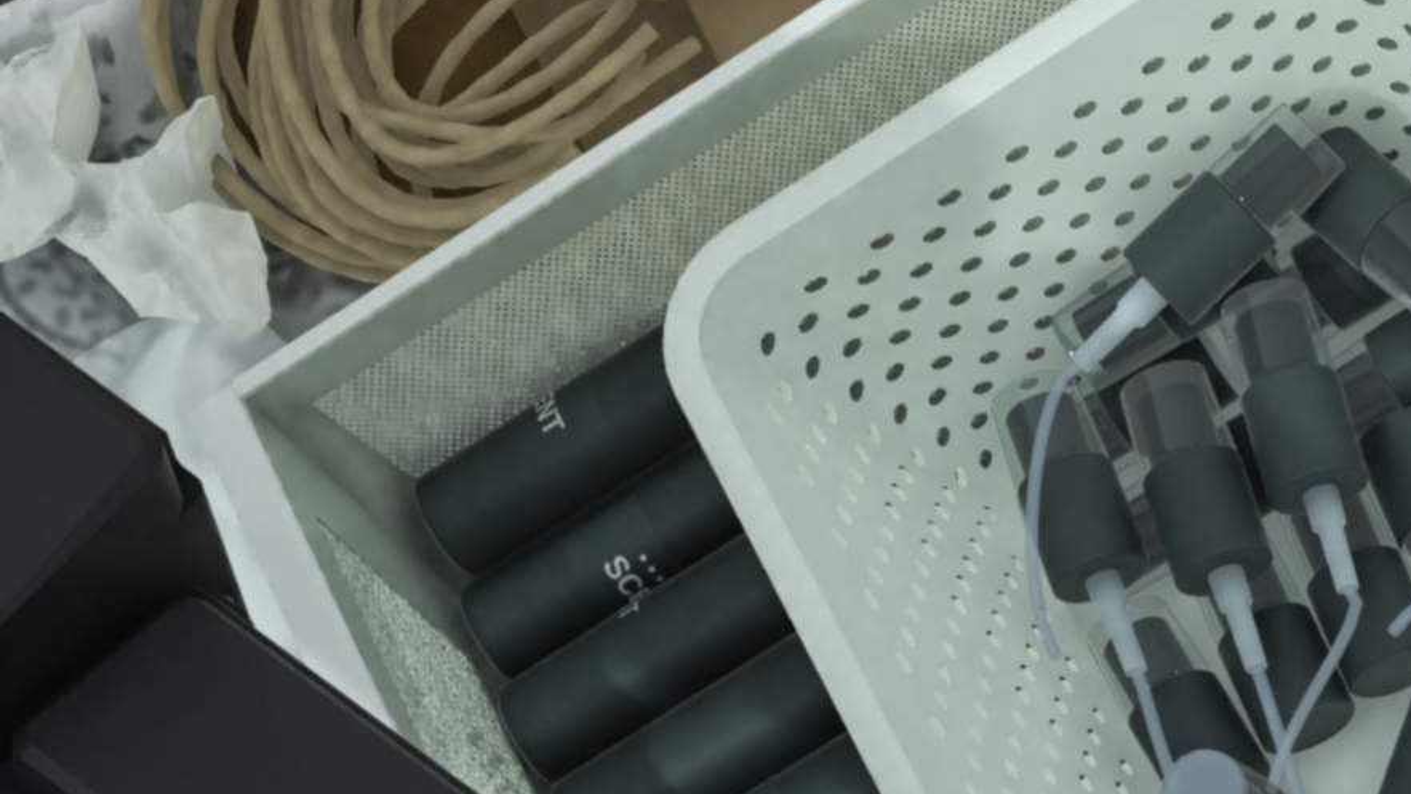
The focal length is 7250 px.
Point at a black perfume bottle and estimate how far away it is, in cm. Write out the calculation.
Position in the image: (589, 425)
Endpoints: (532, 404), (594, 502)
Size in the image = sqrt((594 - 532)^2 + (502 - 404)^2) = 116 px
Physical size ≈ 2.3 cm
Distance from the camera = focal length * physical size / size in the image = 7250 * 2.3 / 116 = 143.8 cm
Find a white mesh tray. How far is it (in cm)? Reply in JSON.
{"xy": [301, 465], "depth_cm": 141.5}
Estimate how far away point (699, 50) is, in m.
1.465
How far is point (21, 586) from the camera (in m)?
1.138
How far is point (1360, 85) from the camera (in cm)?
141.4
